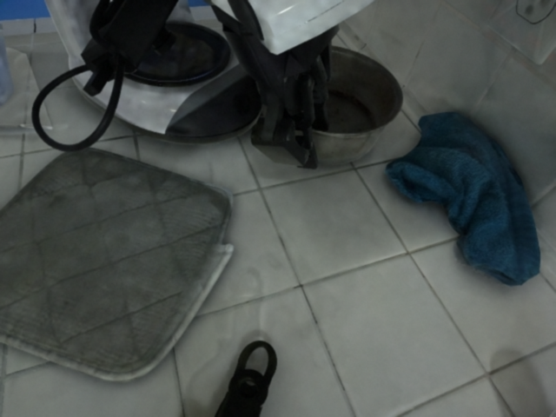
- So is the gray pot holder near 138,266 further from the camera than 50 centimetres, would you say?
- No
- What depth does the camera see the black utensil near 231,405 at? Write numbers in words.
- Nineteen centimetres
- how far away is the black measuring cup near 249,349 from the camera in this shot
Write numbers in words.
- Twenty-two centimetres
